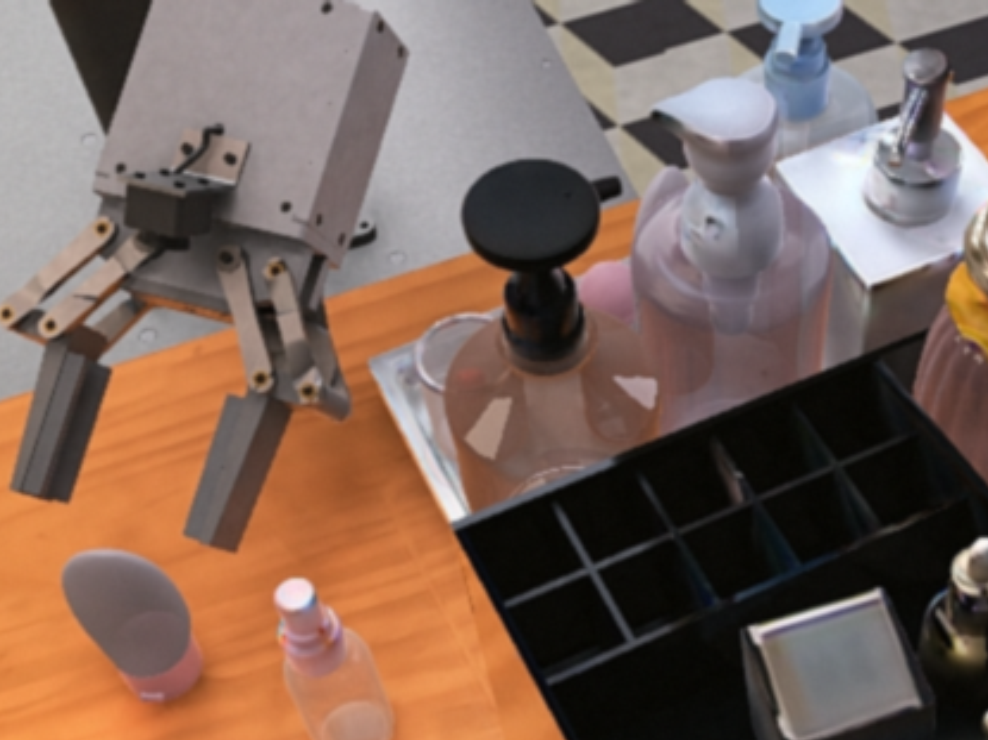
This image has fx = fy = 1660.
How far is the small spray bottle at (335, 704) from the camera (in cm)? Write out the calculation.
True size: about 3.2 cm
Edges: (302, 721), (380, 683)
Size in the image = sqrt((380 - 302)^2 + (721 - 683)^2) = 87 px
Depth = focal length * true size / size in the image = 1660 * 3.2 / 87 = 61.1 cm
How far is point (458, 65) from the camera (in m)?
1.357
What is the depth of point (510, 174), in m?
0.549
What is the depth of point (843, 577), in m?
0.490
